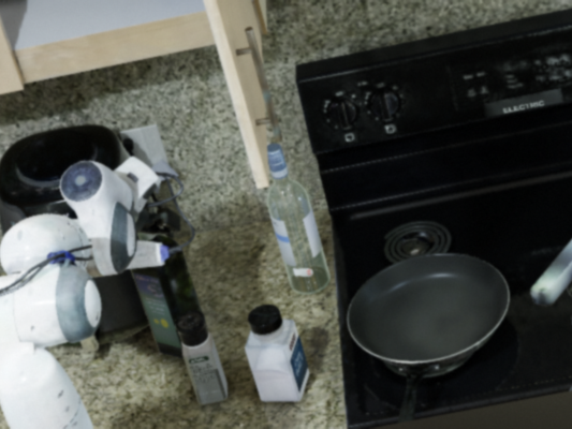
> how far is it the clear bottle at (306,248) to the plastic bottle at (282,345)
0.28 m
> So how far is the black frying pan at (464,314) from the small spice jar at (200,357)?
It's about 0.45 m.
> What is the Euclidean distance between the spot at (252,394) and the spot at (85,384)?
Roughly 0.32 m in a straight line.
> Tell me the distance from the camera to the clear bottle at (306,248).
It's about 4.40 m away.
